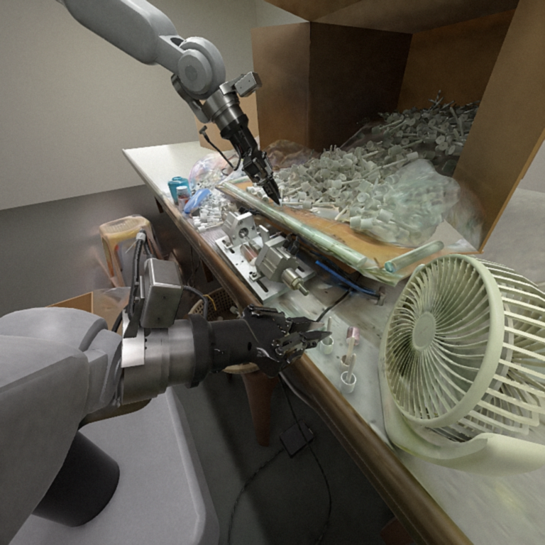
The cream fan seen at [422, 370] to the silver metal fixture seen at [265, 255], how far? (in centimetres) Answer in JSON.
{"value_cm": 32.4}

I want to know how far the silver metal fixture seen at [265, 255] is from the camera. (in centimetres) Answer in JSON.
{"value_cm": 47.6}

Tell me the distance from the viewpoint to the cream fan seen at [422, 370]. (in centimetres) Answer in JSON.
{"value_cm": 22.2}

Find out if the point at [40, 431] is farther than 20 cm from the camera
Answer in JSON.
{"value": false}

